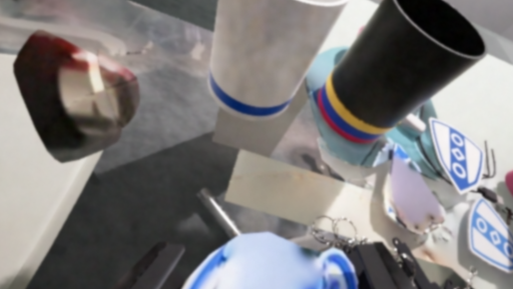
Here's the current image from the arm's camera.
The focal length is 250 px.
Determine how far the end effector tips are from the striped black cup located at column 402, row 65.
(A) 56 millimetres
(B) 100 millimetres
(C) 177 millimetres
(C)
